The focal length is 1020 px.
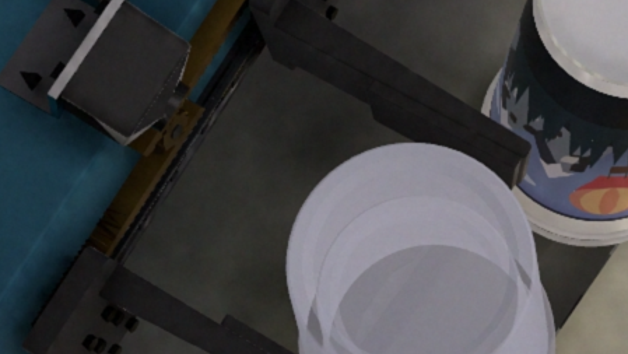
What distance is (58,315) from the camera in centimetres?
23.4

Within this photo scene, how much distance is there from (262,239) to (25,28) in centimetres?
22.2

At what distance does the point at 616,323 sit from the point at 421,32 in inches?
6.24

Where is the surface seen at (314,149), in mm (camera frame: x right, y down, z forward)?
(0, -13, 467)

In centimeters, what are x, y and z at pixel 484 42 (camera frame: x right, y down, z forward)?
(7.8, -6.2, 46.9)

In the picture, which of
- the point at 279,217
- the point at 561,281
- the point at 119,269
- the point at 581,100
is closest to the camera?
the point at 119,269

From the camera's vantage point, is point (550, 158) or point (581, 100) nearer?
point (581, 100)

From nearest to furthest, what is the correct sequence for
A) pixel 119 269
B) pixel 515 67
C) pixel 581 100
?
pixel 119 269, pixel 581 100, pixel 515 67

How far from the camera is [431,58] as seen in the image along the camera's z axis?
1.544 ft

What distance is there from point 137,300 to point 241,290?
21.5cm

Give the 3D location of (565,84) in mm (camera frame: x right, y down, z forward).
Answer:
(74, -27, 300)

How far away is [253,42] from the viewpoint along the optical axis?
275 millimetres

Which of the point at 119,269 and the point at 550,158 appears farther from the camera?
the point at 550,158

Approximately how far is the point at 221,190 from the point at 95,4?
223 mm

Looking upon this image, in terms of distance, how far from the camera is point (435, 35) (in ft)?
1.55

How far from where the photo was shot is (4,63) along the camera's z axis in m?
0.25

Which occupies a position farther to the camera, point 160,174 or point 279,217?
point 279,217

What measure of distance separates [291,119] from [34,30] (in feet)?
0.76

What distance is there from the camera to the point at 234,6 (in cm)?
25.1

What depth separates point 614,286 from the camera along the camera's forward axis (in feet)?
1.41

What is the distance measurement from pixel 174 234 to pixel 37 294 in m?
0.22

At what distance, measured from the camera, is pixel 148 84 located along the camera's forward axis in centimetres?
21.3

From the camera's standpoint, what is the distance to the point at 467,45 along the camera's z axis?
470mm
